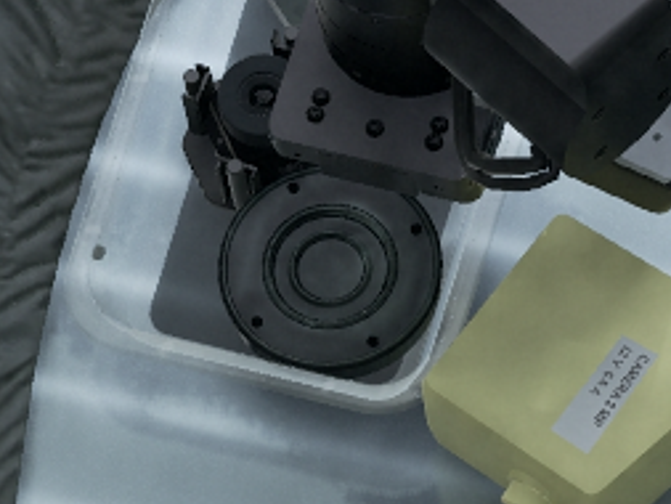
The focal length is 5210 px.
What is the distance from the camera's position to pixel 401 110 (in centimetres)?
160.1

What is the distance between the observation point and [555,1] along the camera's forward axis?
1.475 metres

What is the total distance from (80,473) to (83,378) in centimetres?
3.4

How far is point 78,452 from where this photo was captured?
1701 mm

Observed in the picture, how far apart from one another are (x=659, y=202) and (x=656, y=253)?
10.3cm

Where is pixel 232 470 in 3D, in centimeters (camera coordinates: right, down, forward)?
(-3.4, 7.1, 169.4)

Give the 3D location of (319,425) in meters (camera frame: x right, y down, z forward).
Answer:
(-0.005, 0.057, 1.698)

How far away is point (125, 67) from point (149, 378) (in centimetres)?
11.4

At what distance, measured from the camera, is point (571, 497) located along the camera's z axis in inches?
64.21

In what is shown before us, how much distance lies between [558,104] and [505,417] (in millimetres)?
172

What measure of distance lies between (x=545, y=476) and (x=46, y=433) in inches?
6.95

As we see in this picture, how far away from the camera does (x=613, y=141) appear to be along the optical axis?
1.519 meters

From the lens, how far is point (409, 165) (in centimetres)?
159.3

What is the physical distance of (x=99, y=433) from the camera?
1.703 m

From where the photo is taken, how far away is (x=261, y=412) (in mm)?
1702

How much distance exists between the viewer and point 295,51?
63.45 inches

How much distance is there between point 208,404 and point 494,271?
0.104 metres

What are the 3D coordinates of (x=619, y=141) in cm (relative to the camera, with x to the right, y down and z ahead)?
(8.3, -3.2, 152.2)
